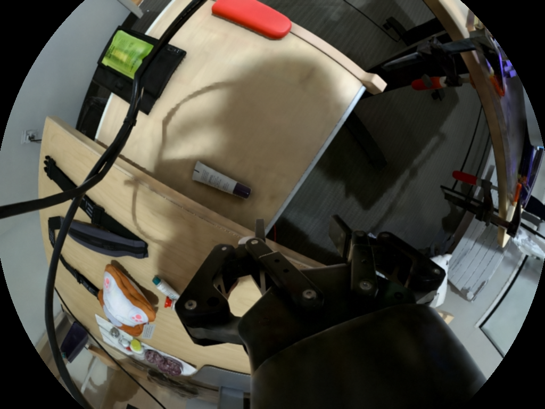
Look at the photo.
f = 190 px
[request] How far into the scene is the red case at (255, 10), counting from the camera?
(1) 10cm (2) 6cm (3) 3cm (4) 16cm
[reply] 4
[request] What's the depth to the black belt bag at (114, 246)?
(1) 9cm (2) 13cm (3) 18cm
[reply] 3
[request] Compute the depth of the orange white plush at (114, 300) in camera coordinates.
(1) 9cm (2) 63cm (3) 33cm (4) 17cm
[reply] 4
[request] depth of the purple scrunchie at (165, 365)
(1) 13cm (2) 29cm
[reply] 2
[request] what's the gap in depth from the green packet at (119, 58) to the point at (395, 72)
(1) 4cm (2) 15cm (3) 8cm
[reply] 2
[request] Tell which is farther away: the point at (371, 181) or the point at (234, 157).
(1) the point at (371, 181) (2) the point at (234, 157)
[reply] 1
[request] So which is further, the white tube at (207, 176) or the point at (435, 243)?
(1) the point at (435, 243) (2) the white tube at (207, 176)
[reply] 1
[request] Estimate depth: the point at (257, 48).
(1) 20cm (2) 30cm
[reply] 1
